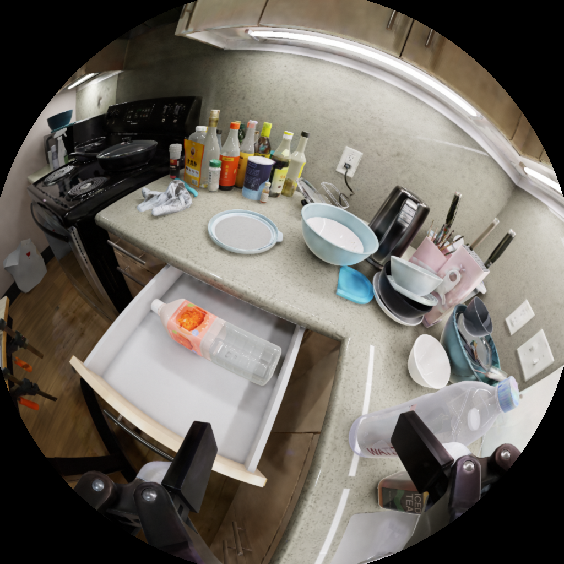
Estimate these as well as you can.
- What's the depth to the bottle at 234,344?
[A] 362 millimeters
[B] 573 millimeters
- A
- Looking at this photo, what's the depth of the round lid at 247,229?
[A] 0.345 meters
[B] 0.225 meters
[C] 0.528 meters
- C
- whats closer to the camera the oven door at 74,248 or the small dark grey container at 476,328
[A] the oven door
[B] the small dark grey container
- B
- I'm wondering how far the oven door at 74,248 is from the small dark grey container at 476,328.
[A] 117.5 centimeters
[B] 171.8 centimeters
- A
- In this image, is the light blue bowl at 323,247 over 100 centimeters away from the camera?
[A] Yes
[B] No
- B
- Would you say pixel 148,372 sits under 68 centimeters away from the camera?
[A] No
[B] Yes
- B
